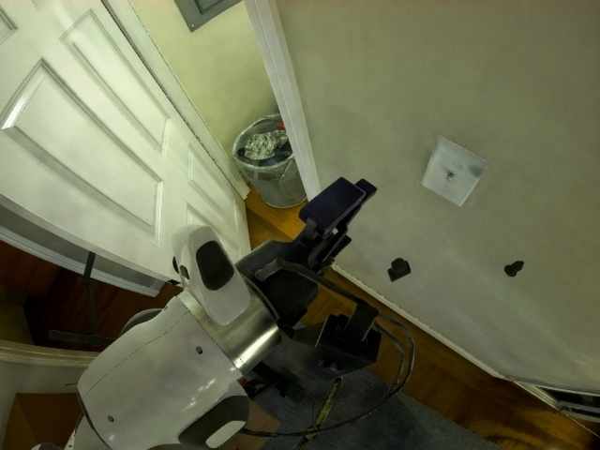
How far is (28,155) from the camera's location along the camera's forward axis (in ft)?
1.088

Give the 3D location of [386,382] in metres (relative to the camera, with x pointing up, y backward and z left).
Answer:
(-0.931, -1.342, -0.511)

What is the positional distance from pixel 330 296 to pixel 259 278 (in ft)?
4.879

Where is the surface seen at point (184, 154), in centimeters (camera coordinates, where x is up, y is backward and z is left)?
(32.0, -111.1, 52.3)

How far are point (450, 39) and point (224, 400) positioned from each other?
398mm

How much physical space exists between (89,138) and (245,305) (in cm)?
67.3

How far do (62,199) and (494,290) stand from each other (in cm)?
101.8

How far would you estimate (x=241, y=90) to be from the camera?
58.80 inches

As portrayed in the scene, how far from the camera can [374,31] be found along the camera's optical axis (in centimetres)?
24.9

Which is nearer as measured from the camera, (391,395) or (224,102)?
(391,395)

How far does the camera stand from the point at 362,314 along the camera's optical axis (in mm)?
137

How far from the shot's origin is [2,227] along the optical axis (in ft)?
2.141

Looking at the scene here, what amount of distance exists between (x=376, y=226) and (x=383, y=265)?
306 millimetres

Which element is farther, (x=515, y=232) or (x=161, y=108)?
(x=161, y=108)

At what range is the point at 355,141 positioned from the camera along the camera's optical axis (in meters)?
0.468

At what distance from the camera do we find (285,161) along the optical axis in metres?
1.490

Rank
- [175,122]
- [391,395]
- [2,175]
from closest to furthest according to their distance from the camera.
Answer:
[391,395] < [2,175] < [175,122]

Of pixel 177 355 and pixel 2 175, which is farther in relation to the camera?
pixel 2 175

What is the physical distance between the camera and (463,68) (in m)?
0.215

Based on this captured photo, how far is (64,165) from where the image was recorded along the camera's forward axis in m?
0.431

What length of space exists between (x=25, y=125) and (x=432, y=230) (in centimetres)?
89.9

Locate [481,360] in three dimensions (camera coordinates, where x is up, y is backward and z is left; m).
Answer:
(-0.777, -1.160, -1.040)

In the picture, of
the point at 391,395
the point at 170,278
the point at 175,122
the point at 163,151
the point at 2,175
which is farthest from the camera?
the point at 175,122
